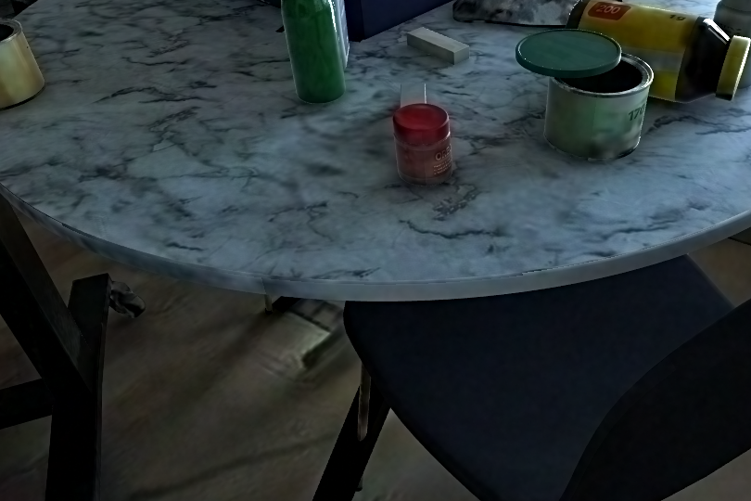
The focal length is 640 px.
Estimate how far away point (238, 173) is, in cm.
54.0
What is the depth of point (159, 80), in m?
0.68
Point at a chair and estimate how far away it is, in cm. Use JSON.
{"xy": [615, 433], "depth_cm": 38.1}
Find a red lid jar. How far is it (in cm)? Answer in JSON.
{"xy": [429, 172], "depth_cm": 50.8}
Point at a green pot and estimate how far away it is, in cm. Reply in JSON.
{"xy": [581, 106], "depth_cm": 51.3}
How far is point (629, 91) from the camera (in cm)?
50.8
